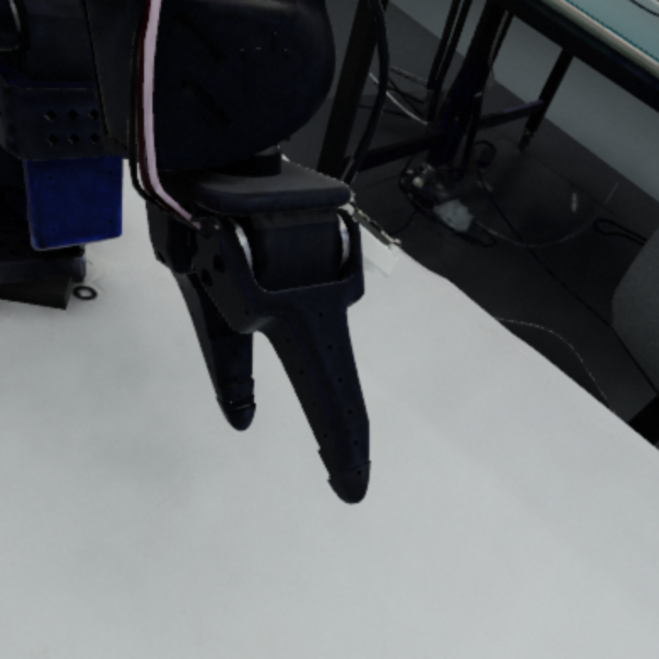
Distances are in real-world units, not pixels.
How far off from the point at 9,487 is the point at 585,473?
0.952 feet

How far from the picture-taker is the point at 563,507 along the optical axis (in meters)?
0.32

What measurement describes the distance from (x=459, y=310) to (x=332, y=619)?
0.25m

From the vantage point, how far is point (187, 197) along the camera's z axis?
18.8 cm

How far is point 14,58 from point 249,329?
15.9 centimetres

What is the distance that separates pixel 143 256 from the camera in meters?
0.39

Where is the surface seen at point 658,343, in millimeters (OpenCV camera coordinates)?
(583, 24, 1020)

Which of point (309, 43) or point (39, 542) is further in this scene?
point (39, 542)

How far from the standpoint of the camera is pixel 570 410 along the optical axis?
383 millimetres

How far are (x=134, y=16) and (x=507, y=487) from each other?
0.860 ft

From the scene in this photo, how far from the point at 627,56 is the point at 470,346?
45.06 inches

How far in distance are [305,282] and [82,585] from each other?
14.5cm

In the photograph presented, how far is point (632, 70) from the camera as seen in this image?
1307 millimetres

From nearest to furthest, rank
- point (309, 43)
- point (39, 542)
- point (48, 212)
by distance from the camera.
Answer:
1. point (309, 43)
2. point (39, 542)
3. point (48, 212)

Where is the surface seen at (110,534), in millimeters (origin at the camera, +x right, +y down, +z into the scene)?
(-85, 84, 256)

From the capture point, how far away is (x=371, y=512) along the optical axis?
290mm

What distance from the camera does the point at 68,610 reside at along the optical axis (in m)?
0.23

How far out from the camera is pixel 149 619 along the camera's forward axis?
23.3cm

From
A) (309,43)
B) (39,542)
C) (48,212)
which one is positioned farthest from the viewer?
(48,212)

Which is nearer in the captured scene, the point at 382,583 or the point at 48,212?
the point at 382,583

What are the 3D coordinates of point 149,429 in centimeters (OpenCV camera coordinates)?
(-7.9, 4.9, 29.8)

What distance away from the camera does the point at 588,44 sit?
135.3 centimetres
